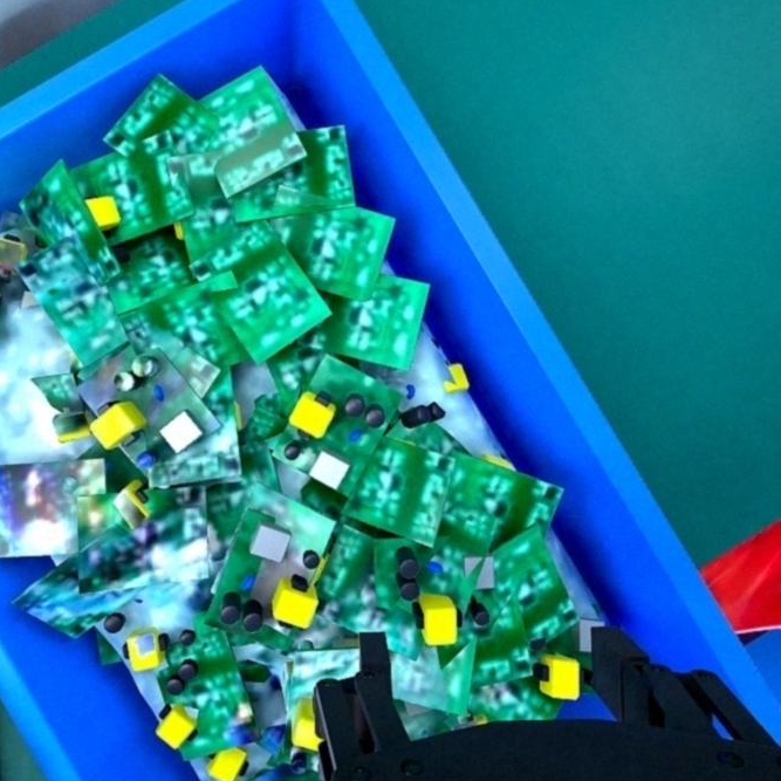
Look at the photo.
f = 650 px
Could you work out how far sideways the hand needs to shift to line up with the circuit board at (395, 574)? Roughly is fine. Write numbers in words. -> left two centimetres
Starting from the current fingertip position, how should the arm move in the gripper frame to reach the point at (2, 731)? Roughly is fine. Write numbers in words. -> left twenty-one centimetres; down nine centimetres; forward thirteen centimetres
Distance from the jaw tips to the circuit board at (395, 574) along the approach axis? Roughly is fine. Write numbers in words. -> seven centimetres
